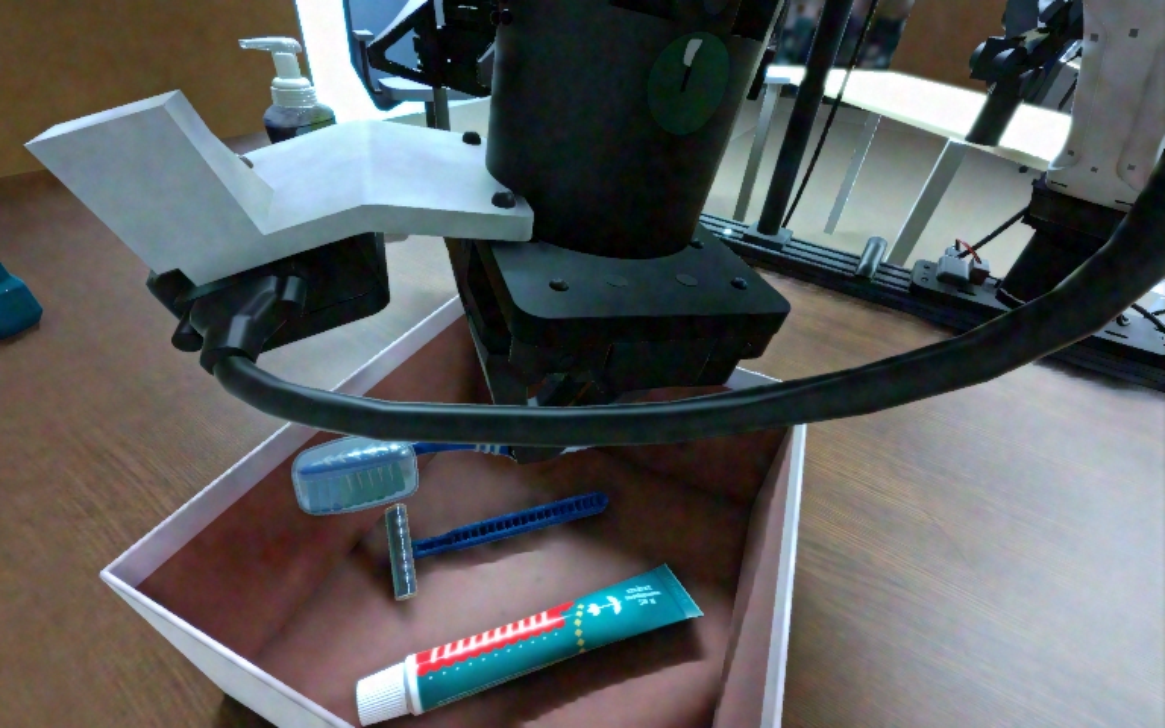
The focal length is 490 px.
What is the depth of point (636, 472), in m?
0.30
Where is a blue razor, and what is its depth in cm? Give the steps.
Position in the image: (592, 502)
Edges: (412, 551), (608, 499)
Span in pixels = sqrt((608 - 412)**2 + (551 - 499)**2) = 203 px
True span ~ 10.5 cm
Depth = focal length * true span / span in pixels = 490 * 10.5 / 203 = 25.3 cm
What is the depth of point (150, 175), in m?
0.08
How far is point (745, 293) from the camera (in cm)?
11.2
